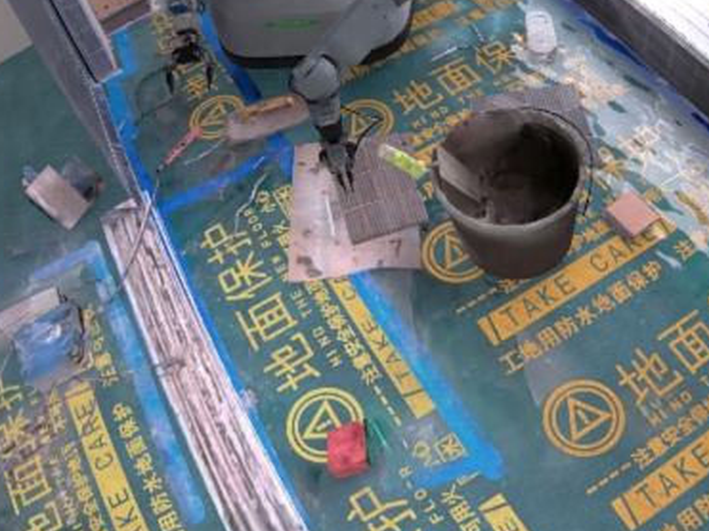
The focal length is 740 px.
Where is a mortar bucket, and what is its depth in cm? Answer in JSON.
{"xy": [499, 148], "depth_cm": 170.2}
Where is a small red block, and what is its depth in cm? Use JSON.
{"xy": [341, 446], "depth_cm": 139.8}
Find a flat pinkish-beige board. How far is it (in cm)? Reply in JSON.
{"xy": [314, 262], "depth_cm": 172.6}
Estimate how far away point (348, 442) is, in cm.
140.2
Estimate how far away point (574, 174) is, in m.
1.618
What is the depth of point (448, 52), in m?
2.103
